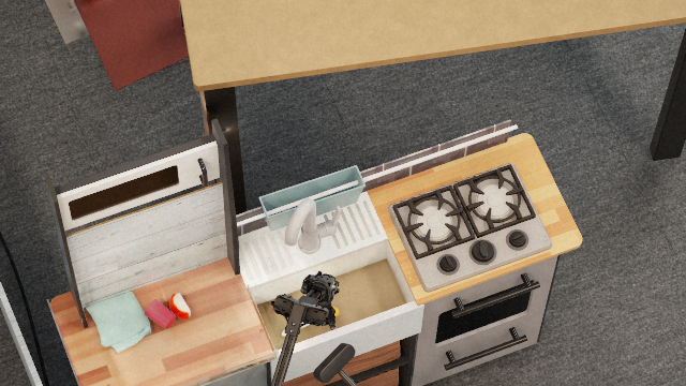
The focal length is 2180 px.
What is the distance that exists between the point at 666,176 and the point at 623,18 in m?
0.744

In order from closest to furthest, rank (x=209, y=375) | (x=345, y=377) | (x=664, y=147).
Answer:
(x=345, y=377)
(x=209, y=375)
(x=664, y=147)

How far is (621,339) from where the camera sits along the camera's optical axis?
504.8 centimetres

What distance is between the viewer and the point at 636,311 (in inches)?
200.04

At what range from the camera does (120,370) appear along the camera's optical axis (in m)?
4.429

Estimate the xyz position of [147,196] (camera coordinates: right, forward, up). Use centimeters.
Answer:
(-37.6, 418.9, -0.7)

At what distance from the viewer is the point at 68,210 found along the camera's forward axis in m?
4.114

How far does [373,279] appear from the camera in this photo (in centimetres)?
464.0

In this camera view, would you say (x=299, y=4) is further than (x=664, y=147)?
No

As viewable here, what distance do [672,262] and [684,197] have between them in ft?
0.574

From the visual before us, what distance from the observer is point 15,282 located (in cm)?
508.8

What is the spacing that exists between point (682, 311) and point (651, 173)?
0.366 metres

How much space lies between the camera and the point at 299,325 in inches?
162.37

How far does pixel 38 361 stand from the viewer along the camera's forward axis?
499.9 cm

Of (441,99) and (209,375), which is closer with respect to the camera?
(209,375)

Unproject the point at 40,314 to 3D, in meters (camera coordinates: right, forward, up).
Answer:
(-0.703, 5.052, -0.282)

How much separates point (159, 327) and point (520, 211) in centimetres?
79.7
